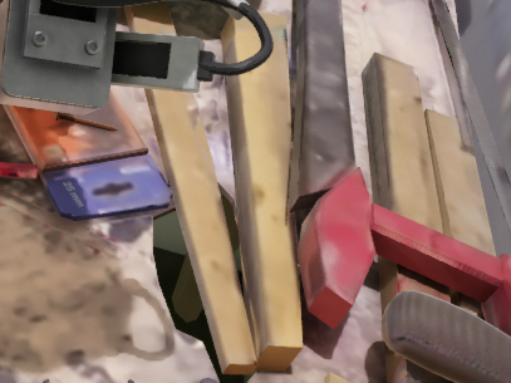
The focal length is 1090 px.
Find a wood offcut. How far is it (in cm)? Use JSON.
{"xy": [193, 173], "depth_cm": 60.5}
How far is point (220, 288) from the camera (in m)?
0.55
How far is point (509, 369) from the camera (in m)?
0.51
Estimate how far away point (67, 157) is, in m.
0.59
